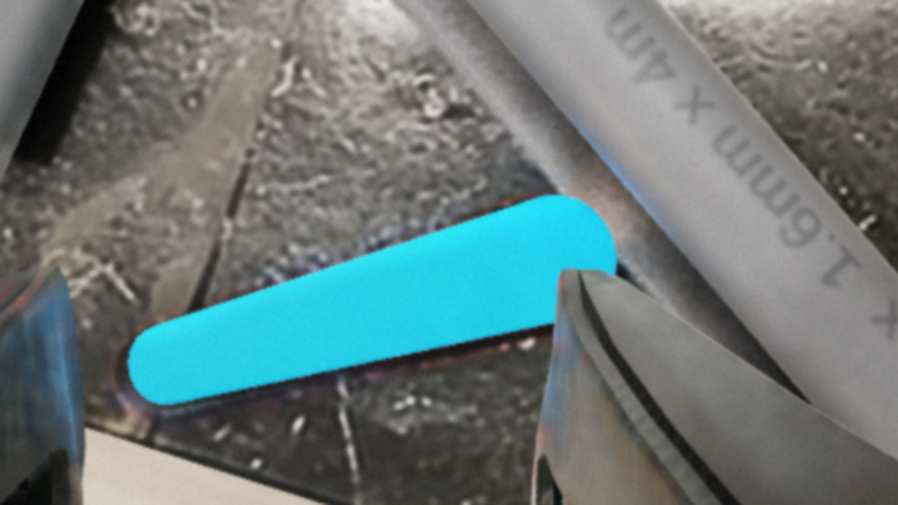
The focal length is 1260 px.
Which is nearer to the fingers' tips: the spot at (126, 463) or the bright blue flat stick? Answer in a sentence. From the fingertips, the nearer of the spot at (126, 463) and the bright blue flat stick is the bright blue flat stick.
